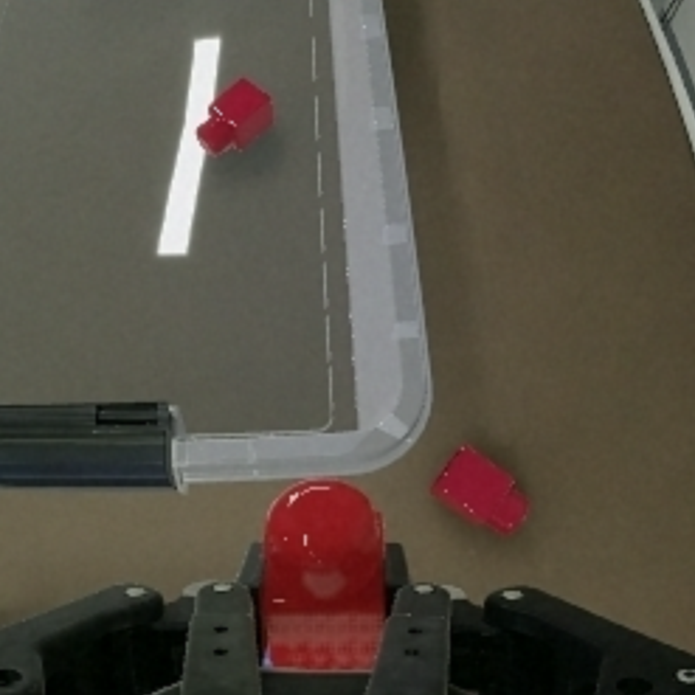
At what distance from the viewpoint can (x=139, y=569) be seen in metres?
0.40

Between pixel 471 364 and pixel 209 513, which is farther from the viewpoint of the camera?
pixel 471 364

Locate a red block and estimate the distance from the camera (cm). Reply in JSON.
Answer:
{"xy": [485, 482], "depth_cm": 39.0}

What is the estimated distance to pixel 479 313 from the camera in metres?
0.46

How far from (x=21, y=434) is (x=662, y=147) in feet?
1.68

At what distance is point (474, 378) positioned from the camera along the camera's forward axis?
0.44 meters

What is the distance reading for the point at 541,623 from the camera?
0.12 metres

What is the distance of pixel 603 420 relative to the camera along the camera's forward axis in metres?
0.43

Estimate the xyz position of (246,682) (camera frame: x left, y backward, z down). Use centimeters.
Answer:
(1.5, -9.1, 5.0)

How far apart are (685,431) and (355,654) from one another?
353mm

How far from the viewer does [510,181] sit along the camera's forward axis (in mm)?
491

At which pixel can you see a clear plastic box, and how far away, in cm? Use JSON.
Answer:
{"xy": [77, 268], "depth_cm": 45.9}

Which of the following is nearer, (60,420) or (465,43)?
(60,420)

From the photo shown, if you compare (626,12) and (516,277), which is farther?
(626,12)

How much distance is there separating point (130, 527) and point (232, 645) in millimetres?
336

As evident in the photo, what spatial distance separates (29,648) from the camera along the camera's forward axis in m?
0.10

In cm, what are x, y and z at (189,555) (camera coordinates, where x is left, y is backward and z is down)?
(9.9, -40.5, 13.2)

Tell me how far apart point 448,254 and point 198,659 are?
0.40 metres

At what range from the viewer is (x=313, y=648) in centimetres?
16.7
